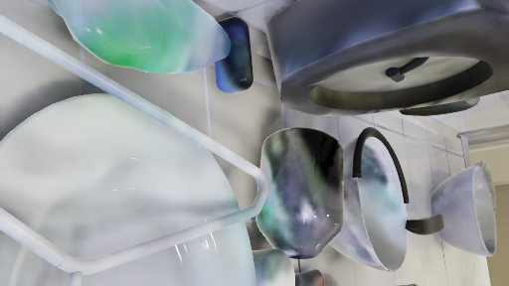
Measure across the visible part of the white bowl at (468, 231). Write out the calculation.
Actual size ≈ 11.2 cm
Edges: (455, 173), (471, 254)
Size in pixels = sqrt((471 - 455)^2 + (254 - 173)^2) = 83 px
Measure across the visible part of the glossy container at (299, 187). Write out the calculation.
Actual size ≈ 9.5 cm
Edges: (299, 127), (299, 259)
Size in pixels = 259 - 127 = 132 px
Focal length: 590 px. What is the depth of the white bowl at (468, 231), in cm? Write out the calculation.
Distance from the camera = focal length * actual size / size in pixels = 590 * 11.2 / 83 = 79.6 cm
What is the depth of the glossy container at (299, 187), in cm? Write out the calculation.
Distance from the camera = focal length * actual size / size in pixels = 590 * 9.5 / 132 = 42.5 cm
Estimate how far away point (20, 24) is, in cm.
28.4
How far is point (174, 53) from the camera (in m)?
0.335
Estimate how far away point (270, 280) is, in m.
0.375
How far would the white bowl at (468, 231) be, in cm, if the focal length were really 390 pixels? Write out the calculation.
Distance from the camera = focal length * actual size / size in pixels = 390 * 11.2 / 83 = 52.6 cm
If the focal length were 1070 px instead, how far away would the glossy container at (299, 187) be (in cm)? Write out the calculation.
Distance from the camera = focal length * actual size / size in pixels = 1070 * 9.5 / 132 = 77.0 cm
